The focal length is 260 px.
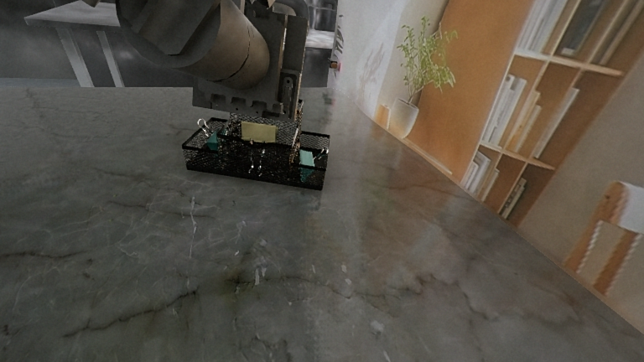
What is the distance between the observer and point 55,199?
0.994 feet

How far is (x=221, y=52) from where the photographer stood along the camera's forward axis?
0.490 ft

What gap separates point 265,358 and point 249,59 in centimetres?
23.4

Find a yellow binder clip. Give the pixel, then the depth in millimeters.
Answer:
(251,128), 365 millimeters

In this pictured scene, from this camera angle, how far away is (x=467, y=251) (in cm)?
32.6

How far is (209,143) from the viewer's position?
0.402 metres

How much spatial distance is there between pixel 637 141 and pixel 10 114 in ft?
2.762

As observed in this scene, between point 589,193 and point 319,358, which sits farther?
point 589,193

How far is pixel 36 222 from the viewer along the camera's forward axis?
27.5 cm

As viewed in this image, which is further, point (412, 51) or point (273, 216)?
point (412, 51)

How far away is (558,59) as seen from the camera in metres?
0.266

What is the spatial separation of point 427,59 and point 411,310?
0.413 meters

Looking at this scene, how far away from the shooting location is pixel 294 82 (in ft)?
0.837

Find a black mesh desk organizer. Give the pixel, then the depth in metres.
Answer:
(291, 158), 0.366 metres

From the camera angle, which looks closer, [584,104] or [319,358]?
[319,358]

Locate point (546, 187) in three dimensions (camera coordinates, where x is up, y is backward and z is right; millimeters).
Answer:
(-8, -317, 278)

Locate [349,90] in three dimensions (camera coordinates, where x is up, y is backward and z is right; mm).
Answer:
(263, -738, 79)

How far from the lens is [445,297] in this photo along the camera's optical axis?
10.64 inches

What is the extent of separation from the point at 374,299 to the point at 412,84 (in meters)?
0.421
